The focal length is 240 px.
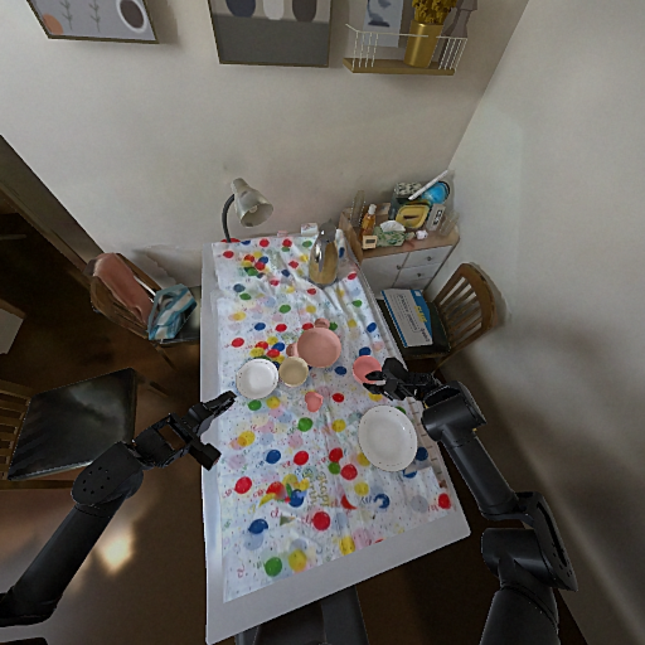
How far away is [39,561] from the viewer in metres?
0.420

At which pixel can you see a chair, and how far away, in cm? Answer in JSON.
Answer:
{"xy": [67, 441], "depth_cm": 98.9}

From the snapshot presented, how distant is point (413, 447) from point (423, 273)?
1.102 m

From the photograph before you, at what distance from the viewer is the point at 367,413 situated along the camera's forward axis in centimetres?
82.0

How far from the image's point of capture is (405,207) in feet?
4.152

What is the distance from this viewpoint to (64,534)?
0.441 meters

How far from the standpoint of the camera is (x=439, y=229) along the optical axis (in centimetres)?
141.1

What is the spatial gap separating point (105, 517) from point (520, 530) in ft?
2.670

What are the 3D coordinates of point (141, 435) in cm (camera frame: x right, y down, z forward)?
(-42.4, 26.5, 56.1)

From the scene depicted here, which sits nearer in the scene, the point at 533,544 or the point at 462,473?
the point at 533,544

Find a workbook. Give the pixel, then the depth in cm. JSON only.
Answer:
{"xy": [415, 328], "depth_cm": 142.4}

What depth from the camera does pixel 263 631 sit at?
1.963ft

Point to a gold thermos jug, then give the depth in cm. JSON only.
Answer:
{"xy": [320, 268], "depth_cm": 97.8}

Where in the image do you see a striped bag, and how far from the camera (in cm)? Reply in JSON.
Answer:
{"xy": [180, 300], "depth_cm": 128.0}

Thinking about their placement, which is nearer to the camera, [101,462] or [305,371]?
[101,462]

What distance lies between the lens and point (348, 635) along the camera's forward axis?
88.5 cm

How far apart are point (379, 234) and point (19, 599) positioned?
1.474 metres

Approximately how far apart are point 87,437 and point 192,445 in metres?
0.798

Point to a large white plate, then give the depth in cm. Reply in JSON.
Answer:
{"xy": [391, 427], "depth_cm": 82.5}

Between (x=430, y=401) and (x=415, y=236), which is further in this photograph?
(x=415, y=236)

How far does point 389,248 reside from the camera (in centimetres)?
128.6

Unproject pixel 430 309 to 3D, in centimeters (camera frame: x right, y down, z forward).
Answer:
(67.9, -8.3, 150.6)
